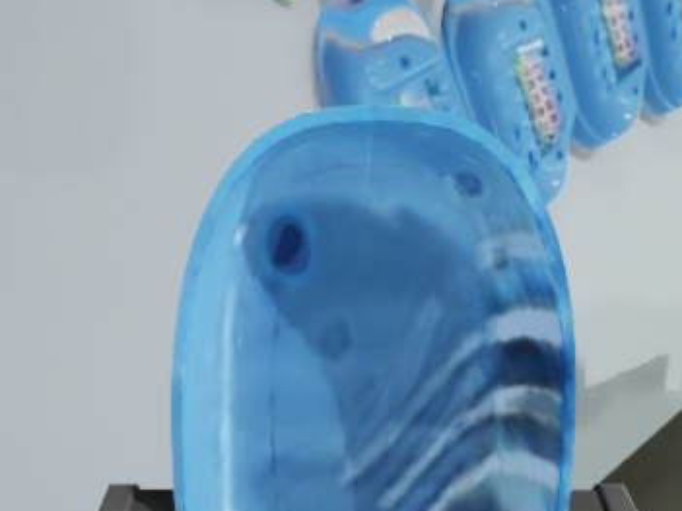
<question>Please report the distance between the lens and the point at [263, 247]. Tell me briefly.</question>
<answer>0.120 m from the camera.</answer>
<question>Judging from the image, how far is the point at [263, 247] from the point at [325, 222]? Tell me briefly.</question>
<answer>0.011 m</answer>
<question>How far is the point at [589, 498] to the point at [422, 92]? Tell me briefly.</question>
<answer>roughly 0.192 m</answer>
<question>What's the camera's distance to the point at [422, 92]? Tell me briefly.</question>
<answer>I'd estimate 0.282 m.</answer>
